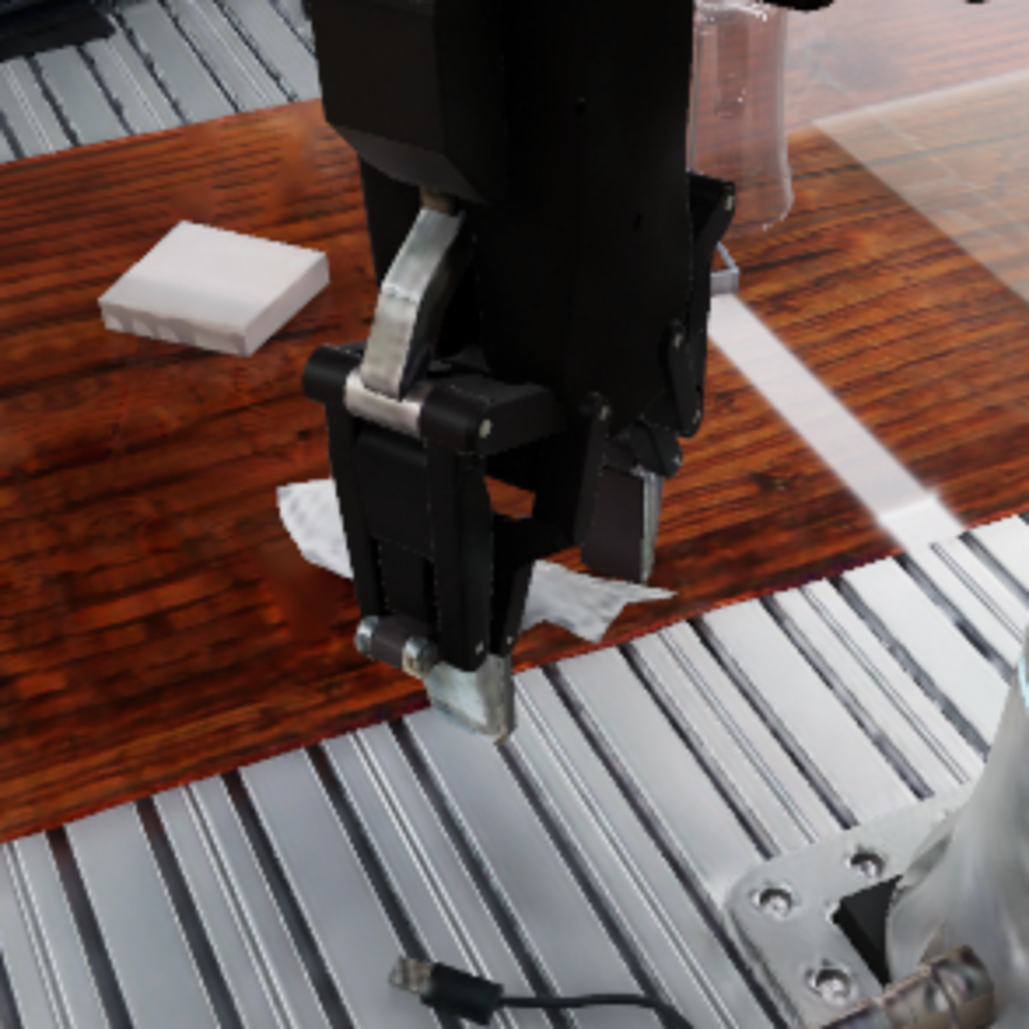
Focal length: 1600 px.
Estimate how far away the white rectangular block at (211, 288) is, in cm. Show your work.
Physical size: about 10.7 cm
Edges: (130, 272), (304, 307)
Size in the image = sqrt((304 - 130)^2 + (307 - 272)^2) = 177 px
Depth = focal length * physical size / size in the image = 1600 * 10.7 / 177 = 96.7 cm
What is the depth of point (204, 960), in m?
0.682
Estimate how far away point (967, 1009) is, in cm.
57.9
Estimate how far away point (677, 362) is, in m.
0.360
